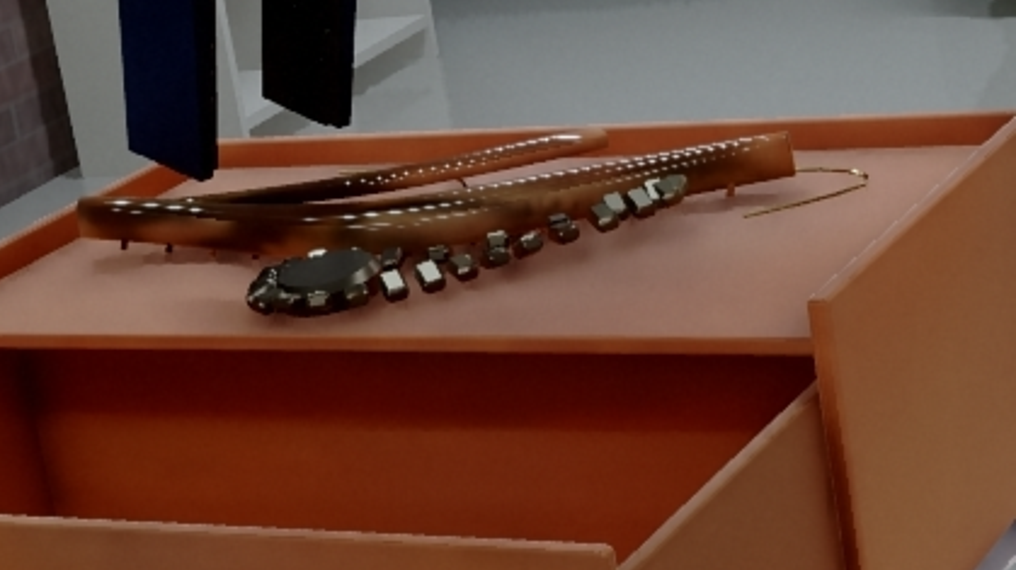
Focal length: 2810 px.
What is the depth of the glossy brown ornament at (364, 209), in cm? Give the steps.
Real size ≈ 17.0 cm
Edge pixels: (121, 243), (792, 151)
Size in the image = √((792 − 121)² + (243 − 151)²) = 677 px
Distance from the camera = focal length × real size / size in the image = 2810 × 17.0 / 677 = 70.6 cm
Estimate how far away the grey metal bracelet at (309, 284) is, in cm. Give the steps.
Real size ≈ 3.7 cm
Edge pixels: (247, 295), (399, 269)
Size in the image = √((399 − 247)² + (295 − 269)²) = 154 px
Distance from the camera = focal length × real size / size in the image = 2810 × 3.7 / 154 = 67.5 cm
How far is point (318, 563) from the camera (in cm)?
51.1
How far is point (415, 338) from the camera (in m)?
0.603
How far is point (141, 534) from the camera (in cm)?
53.0
